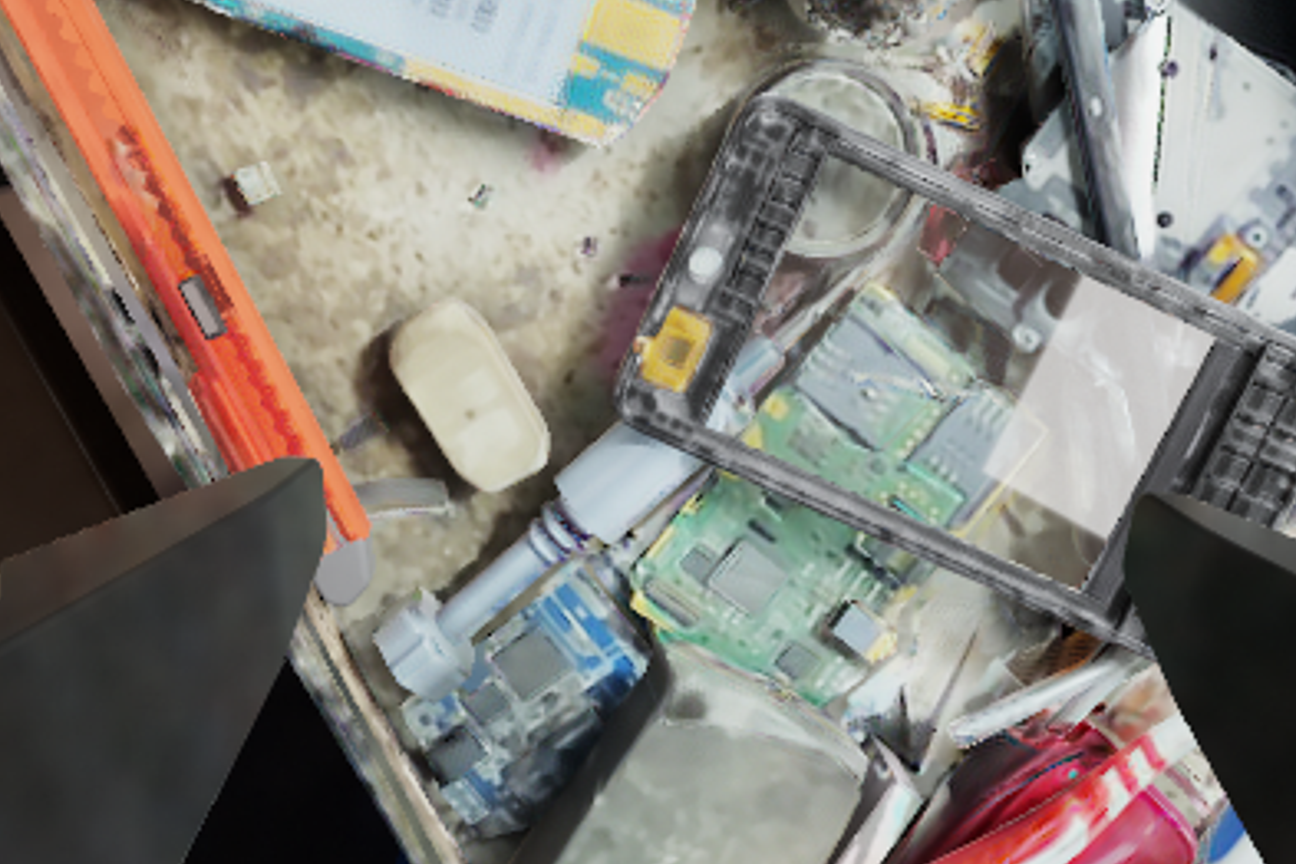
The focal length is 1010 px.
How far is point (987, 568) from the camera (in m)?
0.18
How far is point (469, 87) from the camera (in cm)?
17.6
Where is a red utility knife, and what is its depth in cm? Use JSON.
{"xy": [136, 146], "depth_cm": 17.2}
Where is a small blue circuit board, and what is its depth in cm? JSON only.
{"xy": [486, 760], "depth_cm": 19.8}
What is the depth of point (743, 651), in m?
0.20
